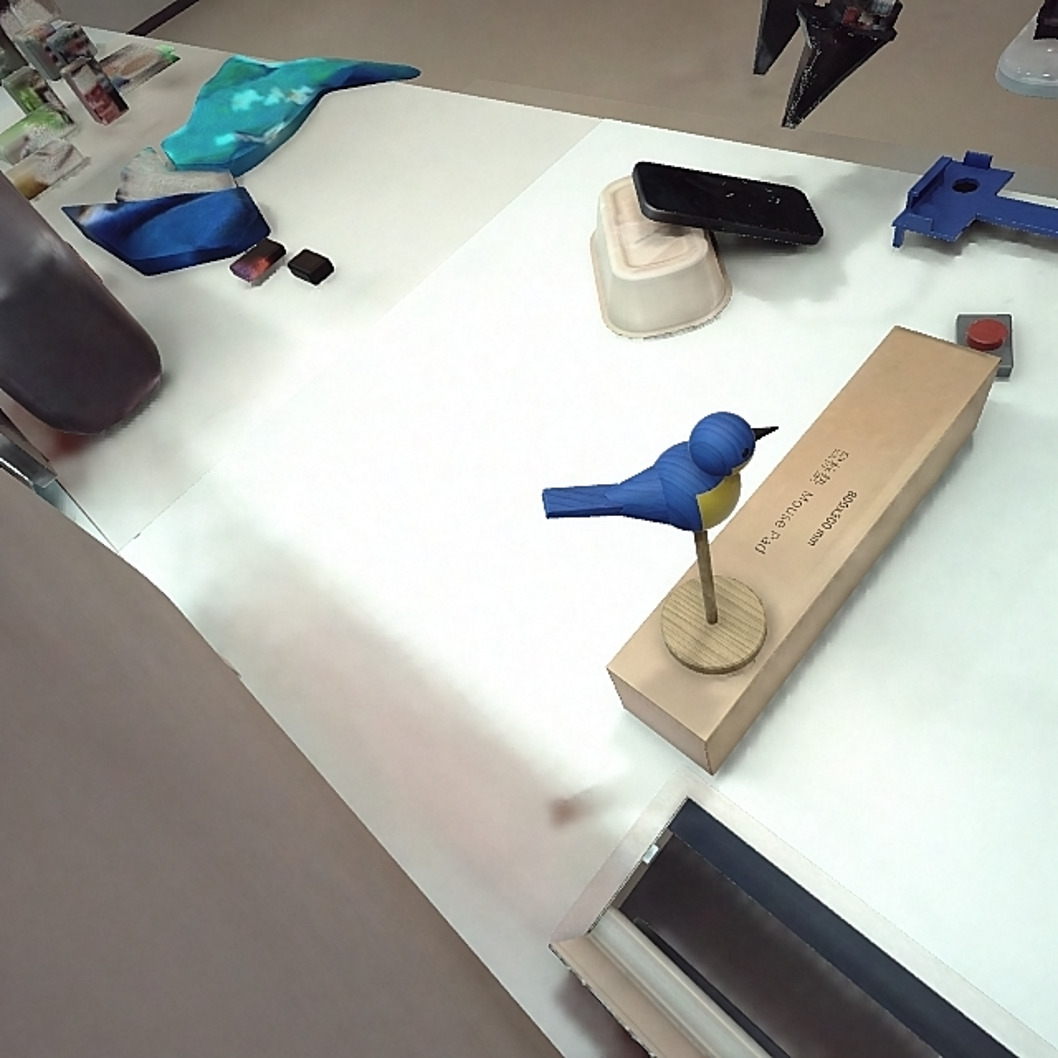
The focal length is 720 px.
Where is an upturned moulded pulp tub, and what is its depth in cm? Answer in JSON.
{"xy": [633, 293], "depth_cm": 59.2}
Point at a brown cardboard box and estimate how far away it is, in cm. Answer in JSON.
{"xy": [824, 546], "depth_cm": 39.1}
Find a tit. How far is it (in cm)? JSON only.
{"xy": [711, 630], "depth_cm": 37.1}
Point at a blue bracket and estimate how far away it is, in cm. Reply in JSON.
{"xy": [941, 189], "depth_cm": 58.1}
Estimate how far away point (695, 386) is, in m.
0.568
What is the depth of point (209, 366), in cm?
76.9
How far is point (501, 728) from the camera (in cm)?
45.4
